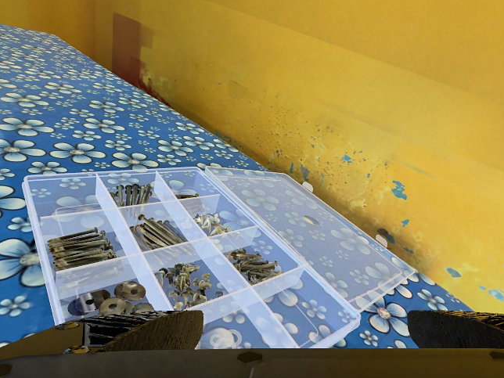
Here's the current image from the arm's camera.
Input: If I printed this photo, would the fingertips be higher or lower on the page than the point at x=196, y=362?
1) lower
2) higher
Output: 2
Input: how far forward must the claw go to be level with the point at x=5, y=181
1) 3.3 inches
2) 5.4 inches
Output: 2
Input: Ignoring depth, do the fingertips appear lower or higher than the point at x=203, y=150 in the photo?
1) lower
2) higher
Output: 1
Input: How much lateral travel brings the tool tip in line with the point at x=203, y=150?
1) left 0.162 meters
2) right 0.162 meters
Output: 1
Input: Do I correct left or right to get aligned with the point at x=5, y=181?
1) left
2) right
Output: 1
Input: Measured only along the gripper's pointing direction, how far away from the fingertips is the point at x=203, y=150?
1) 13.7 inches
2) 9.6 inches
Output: 1
